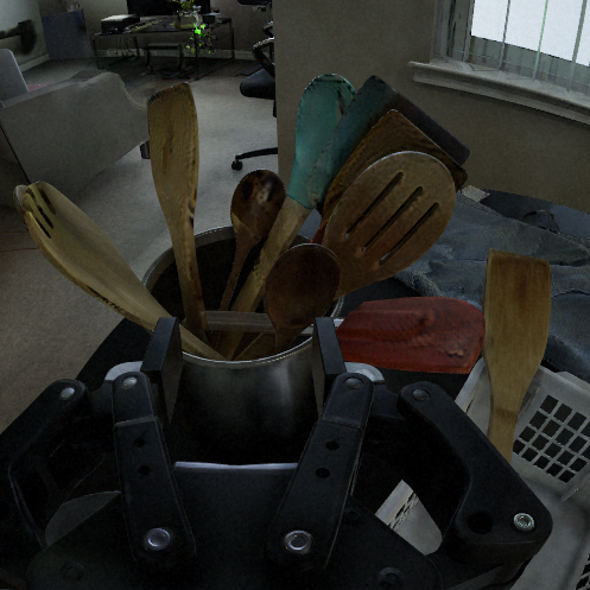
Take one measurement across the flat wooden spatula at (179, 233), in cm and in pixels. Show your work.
True size ≈ 18.3 cm
Edges: (170, 87), (186, 326)
Size in pixels = √((186 − 170)² + (326 − 87)²) = 240 px
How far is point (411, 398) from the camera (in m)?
0.12
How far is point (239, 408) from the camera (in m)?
0.30
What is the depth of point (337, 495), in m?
0.08
